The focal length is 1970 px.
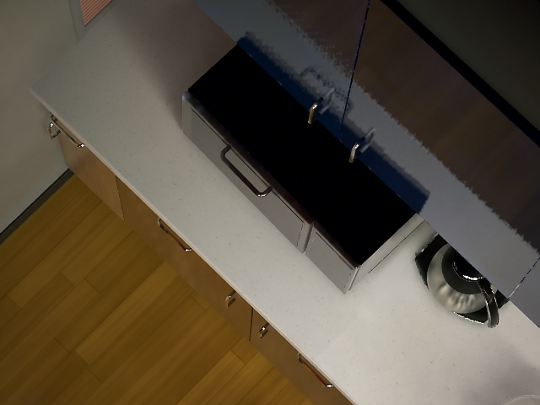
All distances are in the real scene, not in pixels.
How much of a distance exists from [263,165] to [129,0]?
25.03 inches

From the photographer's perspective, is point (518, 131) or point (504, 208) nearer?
point (518, 131)

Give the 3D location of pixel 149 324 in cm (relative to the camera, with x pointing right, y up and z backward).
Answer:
(-31.1, -31.5, -509.3)

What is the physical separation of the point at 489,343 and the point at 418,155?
3.084 feet

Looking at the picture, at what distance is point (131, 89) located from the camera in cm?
433.7

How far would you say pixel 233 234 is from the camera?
4267 mm

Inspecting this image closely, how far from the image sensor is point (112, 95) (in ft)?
14.21

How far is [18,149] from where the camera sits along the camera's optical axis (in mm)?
4623

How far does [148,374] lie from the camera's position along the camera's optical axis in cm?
506.2

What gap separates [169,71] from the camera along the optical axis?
171.21 inches

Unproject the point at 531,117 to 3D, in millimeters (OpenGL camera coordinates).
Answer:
(380, 123, -2862)

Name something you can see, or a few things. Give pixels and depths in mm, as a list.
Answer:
- cupboard door (457, 176): 3311 mm
- steel coffee carafe (445, 292): 4138 mm

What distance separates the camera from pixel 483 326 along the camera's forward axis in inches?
166.67

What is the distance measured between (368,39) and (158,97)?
128.7 cm

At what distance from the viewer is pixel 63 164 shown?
5.05 meters

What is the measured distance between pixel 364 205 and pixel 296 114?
0.766 feet

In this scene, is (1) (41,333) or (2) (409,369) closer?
(2) (409,369)

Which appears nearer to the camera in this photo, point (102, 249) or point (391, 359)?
point (391, 359)
